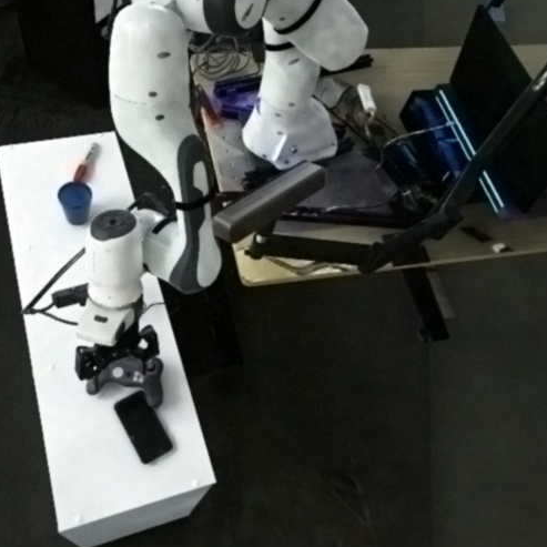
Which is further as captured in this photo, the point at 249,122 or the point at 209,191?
the point at 249,122

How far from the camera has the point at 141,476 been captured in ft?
3.403

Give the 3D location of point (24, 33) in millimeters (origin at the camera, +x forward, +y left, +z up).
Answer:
(2126, 990, 956)

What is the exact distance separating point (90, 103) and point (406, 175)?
1489 millimetres

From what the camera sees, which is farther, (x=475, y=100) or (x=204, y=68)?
(x=204, y=68)

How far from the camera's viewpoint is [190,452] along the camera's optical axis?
1.080 metres

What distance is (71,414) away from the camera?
1062mm

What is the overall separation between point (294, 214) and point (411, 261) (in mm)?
277

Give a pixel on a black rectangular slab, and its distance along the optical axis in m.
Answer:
[149, 437], 1.066 m

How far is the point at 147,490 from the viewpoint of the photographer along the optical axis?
1.028m

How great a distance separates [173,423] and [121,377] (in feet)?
0.458

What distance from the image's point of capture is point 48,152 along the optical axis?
134.9cm

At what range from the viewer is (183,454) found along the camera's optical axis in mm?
1075

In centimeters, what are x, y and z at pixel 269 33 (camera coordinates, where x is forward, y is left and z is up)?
(104.0, 0.9, 45.0)

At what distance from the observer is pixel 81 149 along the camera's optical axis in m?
1.376

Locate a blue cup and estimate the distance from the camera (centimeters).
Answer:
[80,201], 127.7 centimeters

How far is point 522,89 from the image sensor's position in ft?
3.713

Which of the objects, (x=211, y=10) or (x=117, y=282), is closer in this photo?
(x=211, y=10)

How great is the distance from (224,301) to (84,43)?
1086 millimetres
